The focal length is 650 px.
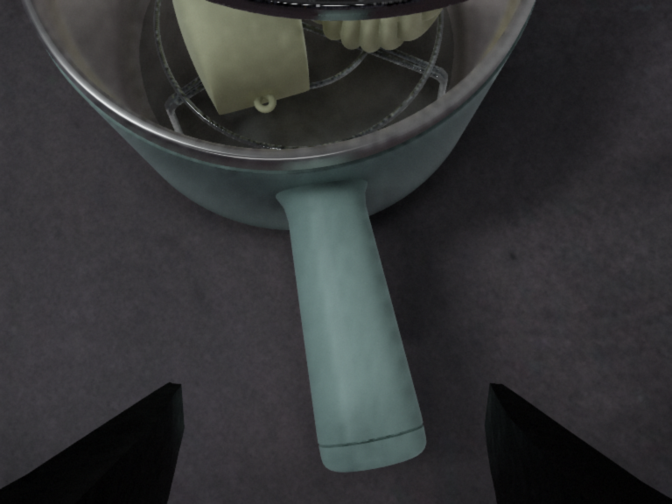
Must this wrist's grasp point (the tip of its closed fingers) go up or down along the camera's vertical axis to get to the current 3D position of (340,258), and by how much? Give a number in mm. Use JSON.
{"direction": "up", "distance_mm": 29}

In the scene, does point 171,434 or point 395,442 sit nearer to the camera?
point 171,434

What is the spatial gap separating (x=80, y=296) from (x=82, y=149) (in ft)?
0.20

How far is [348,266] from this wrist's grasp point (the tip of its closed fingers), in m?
0.07

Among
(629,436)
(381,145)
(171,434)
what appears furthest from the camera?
(629,436)

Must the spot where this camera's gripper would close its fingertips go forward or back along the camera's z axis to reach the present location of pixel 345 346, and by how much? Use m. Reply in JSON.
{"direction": "forward", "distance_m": 0.054}

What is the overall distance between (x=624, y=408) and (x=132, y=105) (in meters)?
0.22

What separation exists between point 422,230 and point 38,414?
0.16m

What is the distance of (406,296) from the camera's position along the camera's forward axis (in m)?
0.25

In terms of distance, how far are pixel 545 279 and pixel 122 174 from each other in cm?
17.4

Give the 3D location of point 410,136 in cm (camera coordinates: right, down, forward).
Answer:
(2.0, -3.2, 17.8)

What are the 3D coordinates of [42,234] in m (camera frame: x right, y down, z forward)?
(-0.117, -0.007, 0.259)

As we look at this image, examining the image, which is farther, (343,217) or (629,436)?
(629,436)

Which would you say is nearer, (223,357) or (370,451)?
(370,451)

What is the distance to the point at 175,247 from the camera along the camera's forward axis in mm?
257

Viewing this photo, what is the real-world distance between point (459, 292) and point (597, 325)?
5.4 cm

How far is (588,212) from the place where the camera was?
0.26 metres

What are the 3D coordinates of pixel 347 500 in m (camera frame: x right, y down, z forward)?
(0.004, 0.091, 0.239)

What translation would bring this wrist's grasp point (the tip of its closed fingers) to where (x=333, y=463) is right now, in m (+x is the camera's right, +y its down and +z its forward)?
(-0.001, 0.028, 0.053)

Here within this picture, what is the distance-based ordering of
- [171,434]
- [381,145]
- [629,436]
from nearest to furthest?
[171,434], [381,145], [629,436]

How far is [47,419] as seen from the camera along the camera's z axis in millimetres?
245

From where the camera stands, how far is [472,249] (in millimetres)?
256

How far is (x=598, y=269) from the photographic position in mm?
254

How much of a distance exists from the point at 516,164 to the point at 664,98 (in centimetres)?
6.8

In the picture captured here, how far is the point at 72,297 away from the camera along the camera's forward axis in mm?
254

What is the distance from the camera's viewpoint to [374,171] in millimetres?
194

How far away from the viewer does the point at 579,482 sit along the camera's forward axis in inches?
3.57
